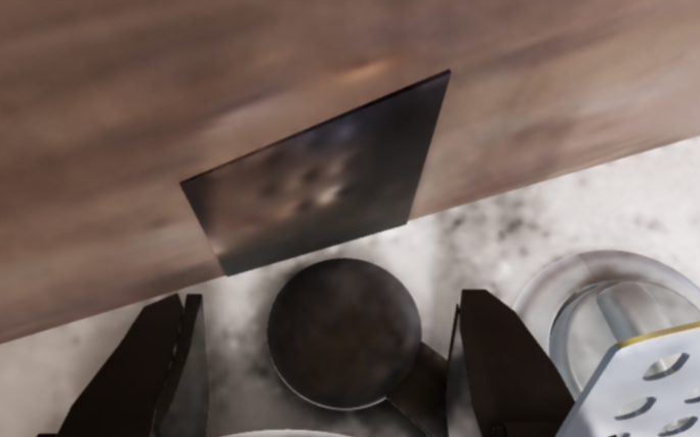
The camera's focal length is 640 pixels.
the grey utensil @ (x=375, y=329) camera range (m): 0.144
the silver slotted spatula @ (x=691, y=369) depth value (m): 0.067
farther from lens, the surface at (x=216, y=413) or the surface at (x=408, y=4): surface at (x=216, y=413)
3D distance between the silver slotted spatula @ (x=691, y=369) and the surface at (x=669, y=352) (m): 0.007
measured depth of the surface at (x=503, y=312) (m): 0.127
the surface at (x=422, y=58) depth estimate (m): 0.100
